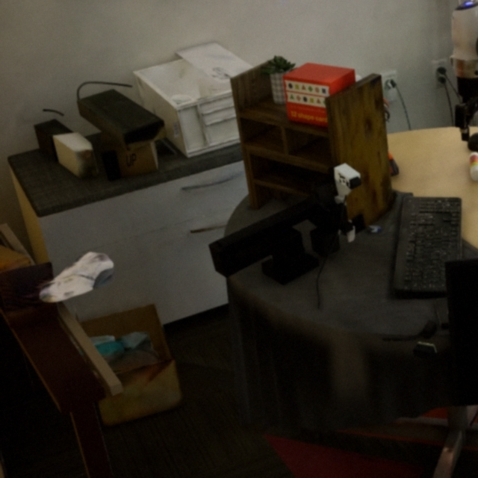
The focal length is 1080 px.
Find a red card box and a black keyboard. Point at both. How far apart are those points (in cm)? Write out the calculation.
Red card box: at (307, 98), depth ≈ 241.5 cm
Black keyboard: at (416, 252), depth ≈ 236.3 cm
Difference in the image plane ≈ 42.3 cm
Depth difference = 241.5 − 236.3 = 5.2 cm
Total distance = √(difference in the image plane² + depth difference²) = √(42.3² + 5.2²) = 42.6 cm
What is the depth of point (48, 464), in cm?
302.9
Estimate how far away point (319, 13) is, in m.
3.901
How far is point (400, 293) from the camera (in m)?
2.242
